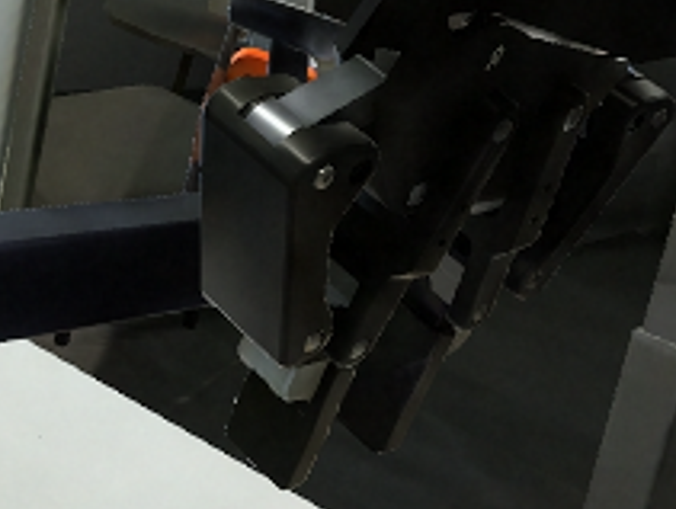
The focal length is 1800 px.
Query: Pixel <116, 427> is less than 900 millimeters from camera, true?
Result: No
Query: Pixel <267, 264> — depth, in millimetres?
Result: Somewhere near 347 millimeters.
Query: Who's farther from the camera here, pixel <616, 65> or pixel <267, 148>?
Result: Pixel <616, 65> lies farther out.
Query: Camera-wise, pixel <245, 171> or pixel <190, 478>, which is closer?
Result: Pixel <245, 171>.
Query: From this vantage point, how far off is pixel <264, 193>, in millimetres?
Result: 335 millimeters, roughly.
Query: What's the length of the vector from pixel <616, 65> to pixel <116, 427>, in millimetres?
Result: Just about 907 millimeters.
